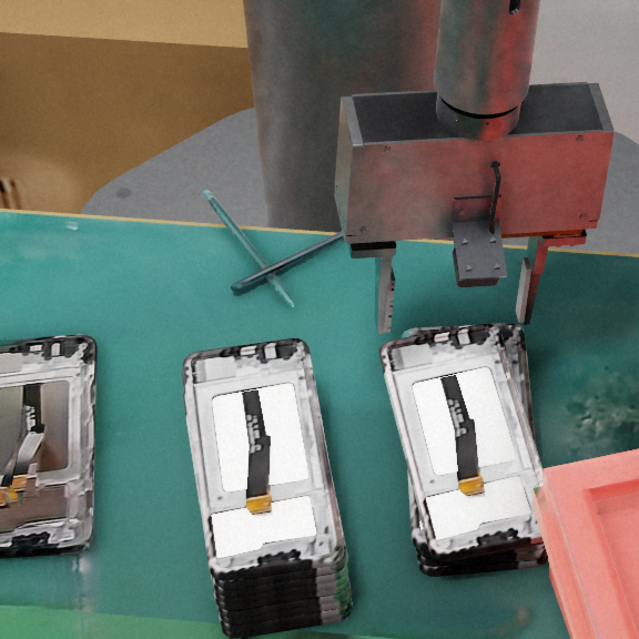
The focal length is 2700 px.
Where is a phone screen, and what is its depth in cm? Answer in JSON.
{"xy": [456, 389], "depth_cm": 161.8}
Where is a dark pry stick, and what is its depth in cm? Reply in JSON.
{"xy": [290, 261], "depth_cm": 172.4}
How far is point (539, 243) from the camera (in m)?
1.551
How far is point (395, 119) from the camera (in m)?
1.477
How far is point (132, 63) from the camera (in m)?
2.424
